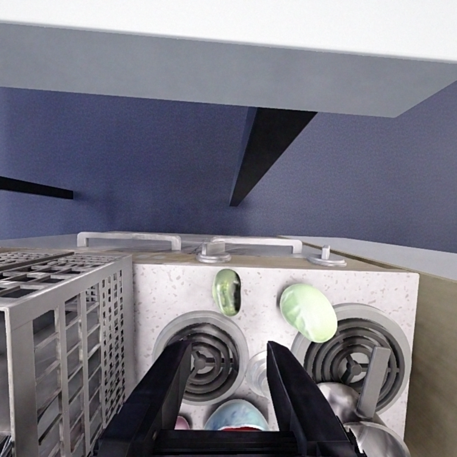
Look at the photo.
Input: To get my fingers lined up with the green toy vegetable at (x=227, y=283), which way and how far do I move sideways, in cm?
Output: Left 0.1 cm.
Input: Tell the distance of the fingers tips to the light blue bowl at (x=237, y=416). Measure in cm.
Output: About 14.8 cm.
Input: Give the horizontal offset in the image from the fingertips to the oven knob at (x=337, y=260). Measure in cm.
Output: Right 17.1 cm.
Input: How far is the green toy cabbage at (x=317, y=325) from the end effector fingertips, in cm?
Output: About 9.5 cm.
